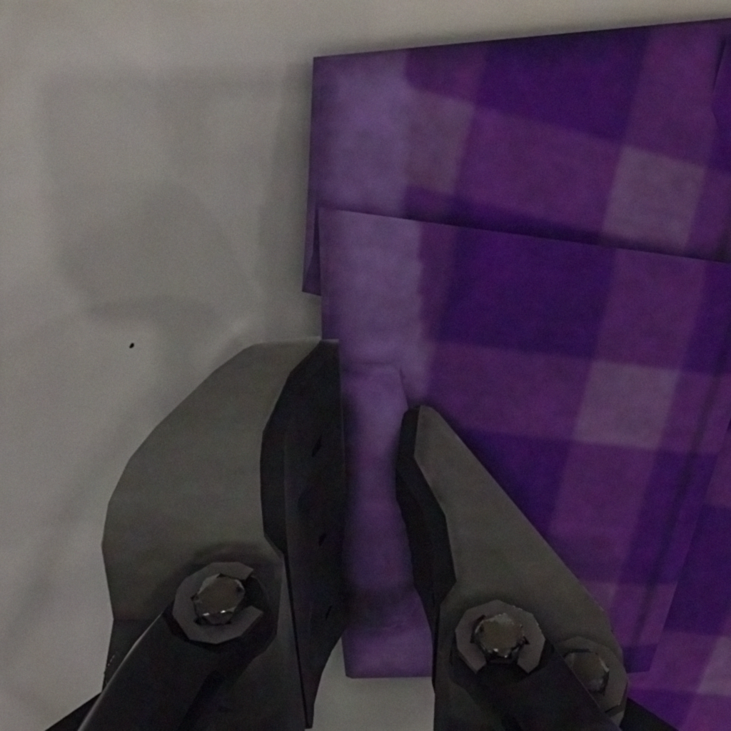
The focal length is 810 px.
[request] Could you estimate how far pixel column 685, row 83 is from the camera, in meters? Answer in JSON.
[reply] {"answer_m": 0.129}
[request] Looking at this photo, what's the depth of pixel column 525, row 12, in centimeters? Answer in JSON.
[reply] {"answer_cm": 13.1}
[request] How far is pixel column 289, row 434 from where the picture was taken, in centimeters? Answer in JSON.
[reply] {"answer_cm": 9.0}
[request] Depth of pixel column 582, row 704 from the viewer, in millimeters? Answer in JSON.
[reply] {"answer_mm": 75}
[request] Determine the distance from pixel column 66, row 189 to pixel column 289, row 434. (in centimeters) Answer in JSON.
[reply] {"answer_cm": 7.0}
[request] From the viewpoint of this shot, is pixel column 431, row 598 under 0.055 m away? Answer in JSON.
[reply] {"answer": false}
